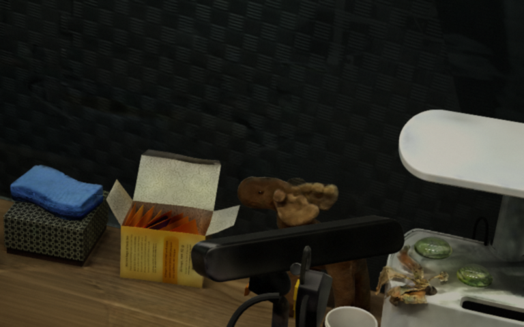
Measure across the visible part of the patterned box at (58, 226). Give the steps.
Real span ~ 14.1 cm
Edge pixels: (4, 228), (105, 225)
Span in the image = sqrt((105 - 4)**2 + (228 - 225)**2) = 101 px
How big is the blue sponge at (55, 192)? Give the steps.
Real span ~ 11.5 cm
Edge pixels: (17, 179), (96, 207)
Span in the image = sqrt((96 - 17)**2 + (207 - 179)**2) = 84 px
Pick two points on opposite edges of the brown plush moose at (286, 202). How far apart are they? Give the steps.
Real span ~ 11.8 cm
Edge pixels: (241, 201), (332, 204)
Span in the image = sqrt((332 - 241)**2 + (204 - 201)**2) = 91 px
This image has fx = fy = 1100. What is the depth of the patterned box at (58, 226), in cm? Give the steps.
Distance from the camera = focal length * real span / span in the image = 1100 * 14.1 / 101 = 153.6 cm
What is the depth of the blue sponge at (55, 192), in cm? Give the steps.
Distance from the camera = focal length * real span / span in the image = 1100 * 11.5 / 84 = 150.6 cm
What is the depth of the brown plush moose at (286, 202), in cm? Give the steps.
Distance from the camera = focal length * real span / span in the image = 1100 * 11.8 / 91 = 142.6 cm
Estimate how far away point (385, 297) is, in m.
1.204
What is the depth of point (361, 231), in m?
0.862
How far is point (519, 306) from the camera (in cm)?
119.8
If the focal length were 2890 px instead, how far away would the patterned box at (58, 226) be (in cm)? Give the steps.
Distance from the camera = focal length * real span / span in the image = 2890 * 14.1 / 101 = 403.5 cm
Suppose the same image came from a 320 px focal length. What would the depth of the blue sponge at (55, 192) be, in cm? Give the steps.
Distance from the camera = focal length * real span / span in the image = 320 * 11.5 / 84 = 43.8 cm
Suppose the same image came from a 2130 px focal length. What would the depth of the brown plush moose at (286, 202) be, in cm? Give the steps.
Distance from the camera = focal length * real span / span in the image = 2130 * 11.8 / 91 = 276.2 cm
